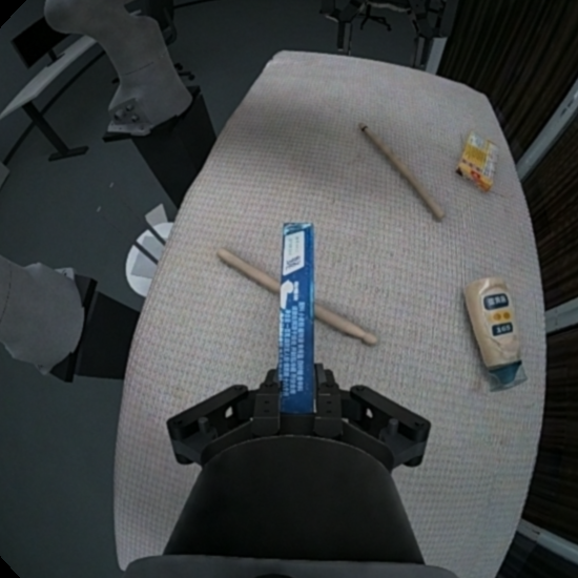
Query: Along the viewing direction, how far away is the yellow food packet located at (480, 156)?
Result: Roughly 393 mm from the viewpoint.
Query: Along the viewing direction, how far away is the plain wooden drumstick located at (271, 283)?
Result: Roughly 342 mm from the viewpoint.
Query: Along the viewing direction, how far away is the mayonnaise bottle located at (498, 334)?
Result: Roughly 272 mm from the viewpoint.
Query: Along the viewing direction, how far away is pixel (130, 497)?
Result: Roughly 272 mm from the viewpoint.
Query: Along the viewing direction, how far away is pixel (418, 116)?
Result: Roughly 460 mm from the viewpoint.
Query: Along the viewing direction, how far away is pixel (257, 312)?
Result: Roughly 348 mm from the viewpoint.
